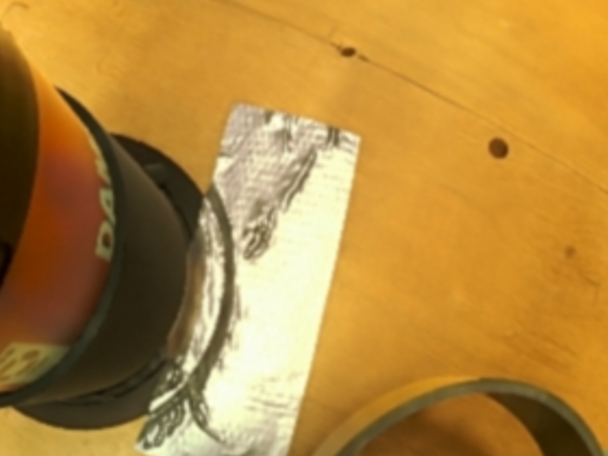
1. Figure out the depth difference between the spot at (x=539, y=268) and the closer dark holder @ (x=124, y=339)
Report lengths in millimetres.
Approx. 61 mm.
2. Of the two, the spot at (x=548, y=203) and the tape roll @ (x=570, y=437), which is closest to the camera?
The tape roll @ (x=570, y=437).
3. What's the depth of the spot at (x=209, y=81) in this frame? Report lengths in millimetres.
Approx. 175 mm.
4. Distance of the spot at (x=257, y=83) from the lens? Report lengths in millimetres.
Approx. 176 mm.
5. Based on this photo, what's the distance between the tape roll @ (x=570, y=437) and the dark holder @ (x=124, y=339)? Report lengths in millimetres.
Approx. 114 mm.
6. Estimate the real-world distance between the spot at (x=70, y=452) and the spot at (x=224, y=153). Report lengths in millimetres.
Approx. 119 mm.
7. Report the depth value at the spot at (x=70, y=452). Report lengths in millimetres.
Approx. 139 mm.
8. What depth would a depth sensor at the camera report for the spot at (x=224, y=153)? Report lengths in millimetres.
Approx. 168 mm.
